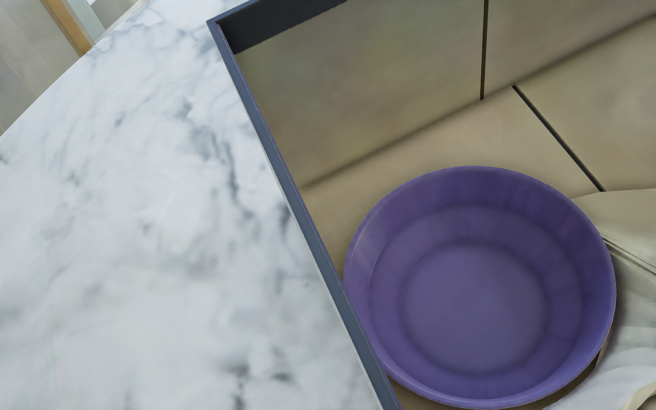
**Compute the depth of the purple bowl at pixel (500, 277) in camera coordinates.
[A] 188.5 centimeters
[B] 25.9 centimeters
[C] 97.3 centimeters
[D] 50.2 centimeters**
B

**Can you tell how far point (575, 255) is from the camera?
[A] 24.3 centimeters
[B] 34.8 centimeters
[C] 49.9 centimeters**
A

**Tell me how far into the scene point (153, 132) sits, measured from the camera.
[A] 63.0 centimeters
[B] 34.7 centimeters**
B

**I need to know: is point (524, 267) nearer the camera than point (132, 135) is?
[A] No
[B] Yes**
B

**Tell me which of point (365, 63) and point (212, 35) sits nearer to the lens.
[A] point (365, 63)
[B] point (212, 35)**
B

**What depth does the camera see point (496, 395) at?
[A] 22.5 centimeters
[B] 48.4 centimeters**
A

